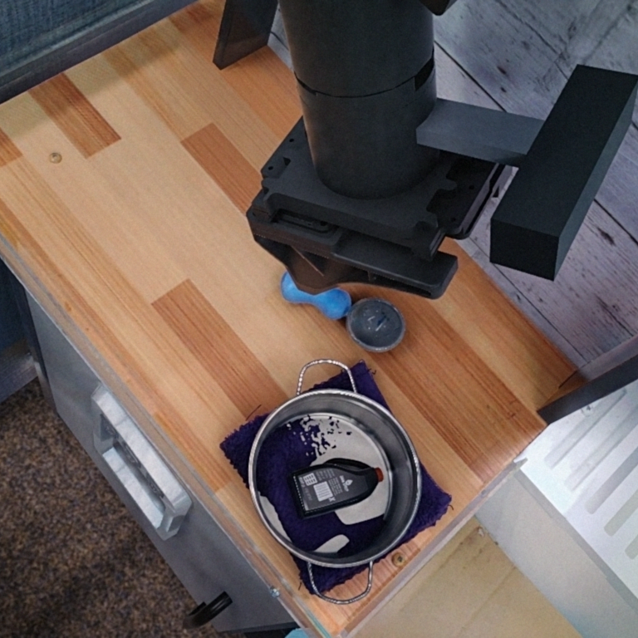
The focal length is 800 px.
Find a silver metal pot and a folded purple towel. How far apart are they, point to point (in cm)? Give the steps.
Silver metal pot: at (404, 493), depth ≈ 44.8 cm
Folded purple towel: at (278, 457), depth ≈ 45.4 cm
Offset across the image ≈ 7.3 cm
Depth offset = 45.4 − 44.8 = 0.6 cm
Straight-line distance = √(offset across the image² + depth offset²) = √(7.3² + 0.6²) = 7.3 cm
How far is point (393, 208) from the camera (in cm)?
34.2
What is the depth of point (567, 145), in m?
0.301
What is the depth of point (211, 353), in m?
0.482
